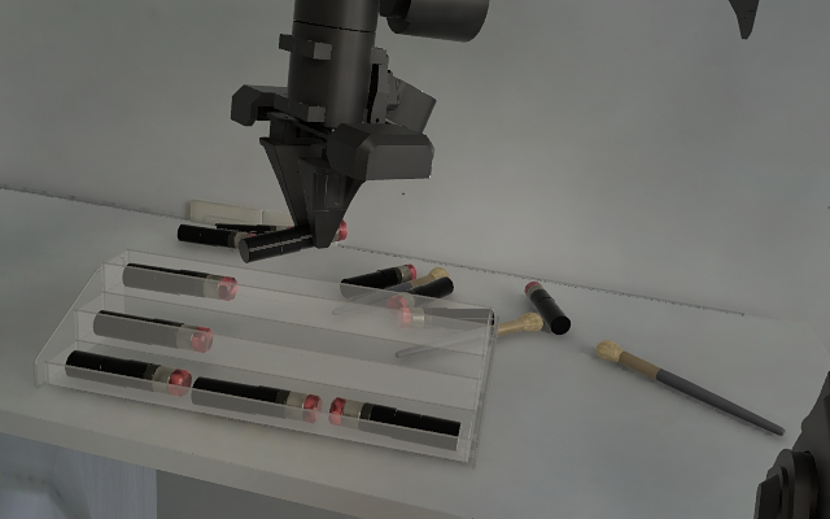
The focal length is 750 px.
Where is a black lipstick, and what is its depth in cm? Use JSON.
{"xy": [214, 387], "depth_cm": 47.6}
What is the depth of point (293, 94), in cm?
51.0
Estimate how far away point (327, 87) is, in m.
0.500
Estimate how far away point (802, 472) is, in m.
0.259
